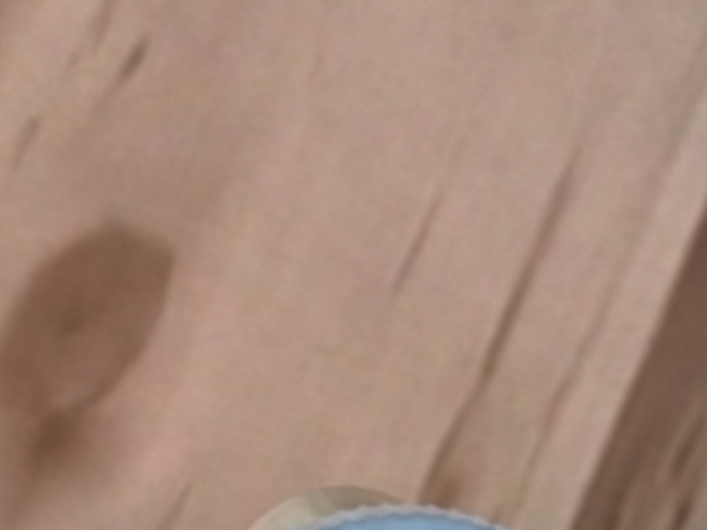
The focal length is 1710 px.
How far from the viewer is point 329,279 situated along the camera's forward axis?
0.215m

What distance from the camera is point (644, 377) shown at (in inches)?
8.52

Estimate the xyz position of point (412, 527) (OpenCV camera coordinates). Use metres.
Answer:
(0.003, 0.014, 0.090)

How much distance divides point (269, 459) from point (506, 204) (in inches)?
1.71

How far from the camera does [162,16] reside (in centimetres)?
21.5

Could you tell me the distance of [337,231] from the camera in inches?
8.47

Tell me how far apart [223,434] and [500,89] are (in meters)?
0.056

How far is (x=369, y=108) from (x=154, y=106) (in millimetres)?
27

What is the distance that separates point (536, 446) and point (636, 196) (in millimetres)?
34

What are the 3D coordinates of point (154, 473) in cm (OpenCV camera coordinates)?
(-2.5, 2.6, 21.2)

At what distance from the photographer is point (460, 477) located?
0.214 meters

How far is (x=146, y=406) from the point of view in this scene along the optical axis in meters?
0.212

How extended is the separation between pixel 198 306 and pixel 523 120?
0.155 feet

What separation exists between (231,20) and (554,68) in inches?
1.63

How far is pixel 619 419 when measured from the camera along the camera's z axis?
0.708 ft

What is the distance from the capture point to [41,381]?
212 millimetres

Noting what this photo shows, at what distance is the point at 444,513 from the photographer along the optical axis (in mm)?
92

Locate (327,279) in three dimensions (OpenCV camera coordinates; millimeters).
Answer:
(-3, 2, 215)
